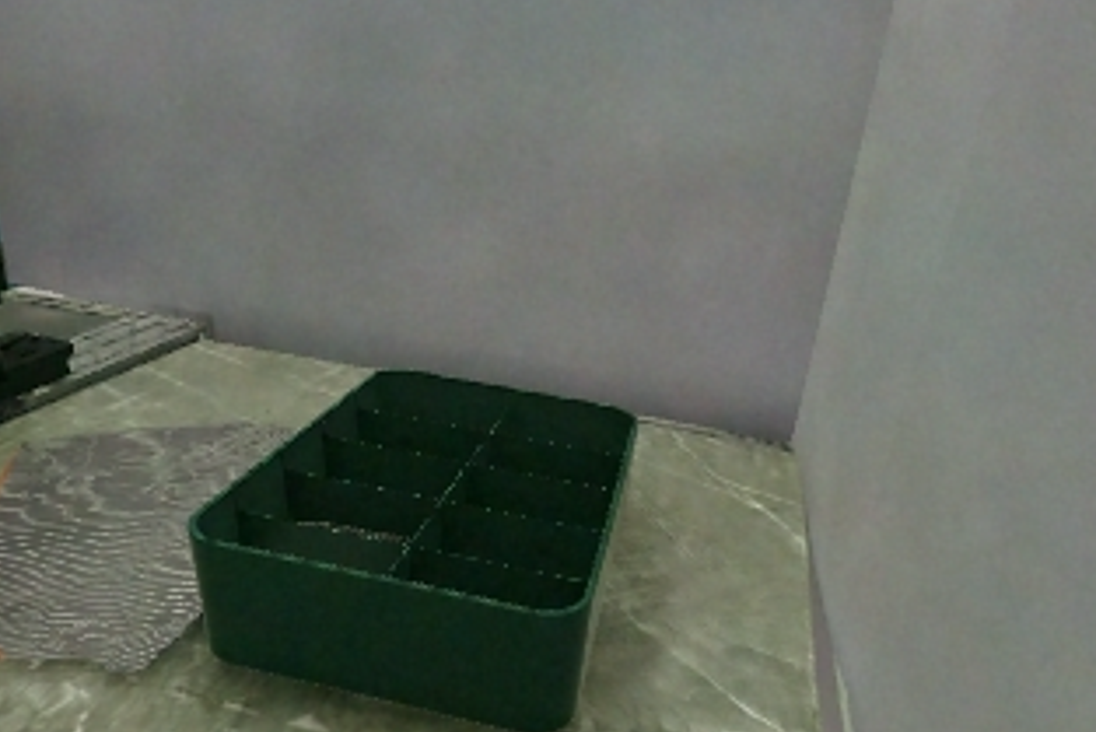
Edge to edge, the dark green divided box spans 248 mm.
